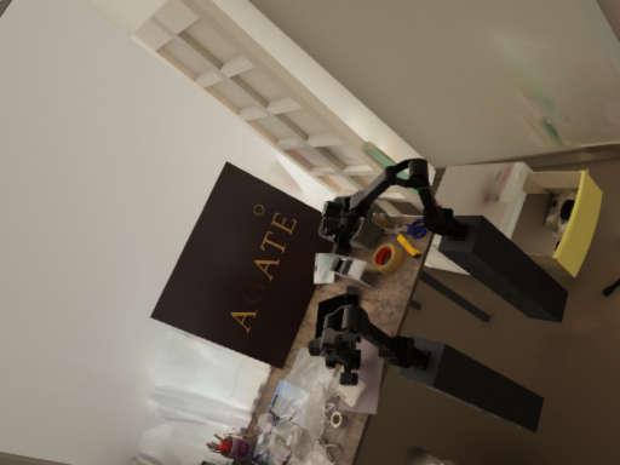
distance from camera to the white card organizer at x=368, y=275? 1.77 m.
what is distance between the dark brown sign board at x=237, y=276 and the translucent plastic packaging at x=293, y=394 0.53 m.
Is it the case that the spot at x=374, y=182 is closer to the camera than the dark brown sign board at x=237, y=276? Yes.
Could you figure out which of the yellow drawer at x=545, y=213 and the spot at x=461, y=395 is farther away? The yellow drawer at x=545, y=213.
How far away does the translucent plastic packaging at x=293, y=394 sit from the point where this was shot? 1.80 m.
